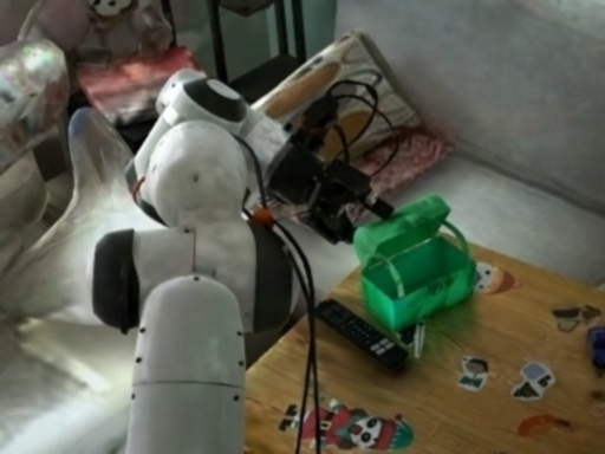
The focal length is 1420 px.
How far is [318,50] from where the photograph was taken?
12.342 ft

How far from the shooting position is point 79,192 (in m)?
2.672

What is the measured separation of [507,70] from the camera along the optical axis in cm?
294.8

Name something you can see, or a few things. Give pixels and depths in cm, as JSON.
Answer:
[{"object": "green box", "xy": [440, 286], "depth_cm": 186.8}, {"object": "plush toy", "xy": [122, 24], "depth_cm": 317.6}, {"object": "black remote control", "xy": [343, 322], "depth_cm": 186.4}]

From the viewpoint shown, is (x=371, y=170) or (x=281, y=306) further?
(x=371, y=170)

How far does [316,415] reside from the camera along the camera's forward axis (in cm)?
140.5

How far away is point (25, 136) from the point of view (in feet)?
8.856

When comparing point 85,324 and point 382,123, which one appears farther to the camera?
point 382,123

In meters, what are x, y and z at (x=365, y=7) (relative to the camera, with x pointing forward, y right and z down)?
(3.198, 0.142, -0.494)

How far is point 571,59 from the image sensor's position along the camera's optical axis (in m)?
2.834

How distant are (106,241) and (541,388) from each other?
0.618 meters

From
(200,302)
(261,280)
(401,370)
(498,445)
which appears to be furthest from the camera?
(401,370)

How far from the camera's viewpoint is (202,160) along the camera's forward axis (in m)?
1.475

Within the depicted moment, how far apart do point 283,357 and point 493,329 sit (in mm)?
278

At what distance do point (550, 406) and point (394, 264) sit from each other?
0.976ft

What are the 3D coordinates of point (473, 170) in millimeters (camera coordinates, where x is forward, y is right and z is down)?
(3053, 367, -121)

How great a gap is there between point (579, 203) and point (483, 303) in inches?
43.05

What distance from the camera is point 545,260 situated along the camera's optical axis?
2794mm
